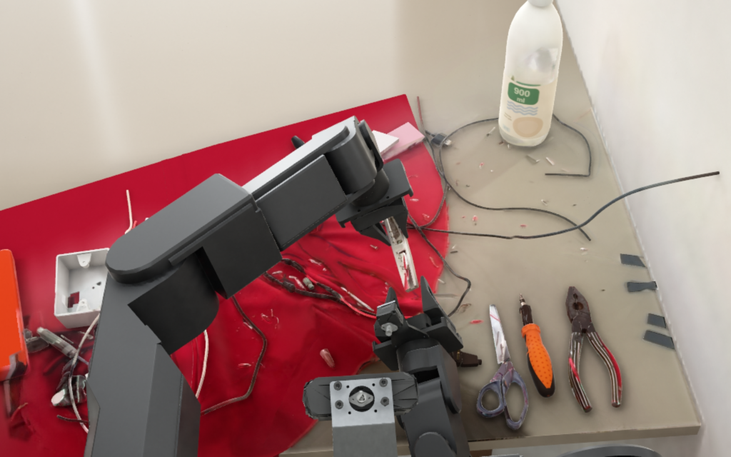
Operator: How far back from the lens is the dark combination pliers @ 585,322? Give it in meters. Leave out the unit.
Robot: 1.48
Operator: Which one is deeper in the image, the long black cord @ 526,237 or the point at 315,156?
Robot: long black cord @ 526,237
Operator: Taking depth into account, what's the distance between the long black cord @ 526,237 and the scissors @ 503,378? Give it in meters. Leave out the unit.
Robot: 0.20
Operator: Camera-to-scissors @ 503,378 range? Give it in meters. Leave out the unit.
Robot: 1.41
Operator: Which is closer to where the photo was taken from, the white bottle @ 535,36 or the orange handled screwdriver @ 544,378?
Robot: orange handled screwdriver
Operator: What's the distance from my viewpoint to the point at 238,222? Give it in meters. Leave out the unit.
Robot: 1.11
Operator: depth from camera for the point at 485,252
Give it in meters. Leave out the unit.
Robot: 1.59
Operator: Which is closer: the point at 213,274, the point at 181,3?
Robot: point at 213,274
